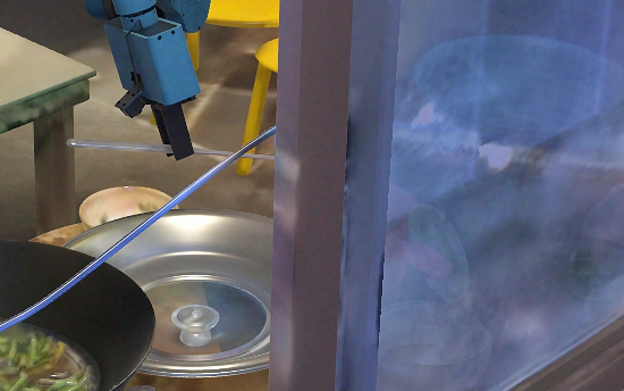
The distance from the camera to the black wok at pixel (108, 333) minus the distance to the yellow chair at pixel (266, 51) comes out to -2.26 meters.
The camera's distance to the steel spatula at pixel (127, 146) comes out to 2.32 meters.
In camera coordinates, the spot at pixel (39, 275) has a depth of 2.01 meters.
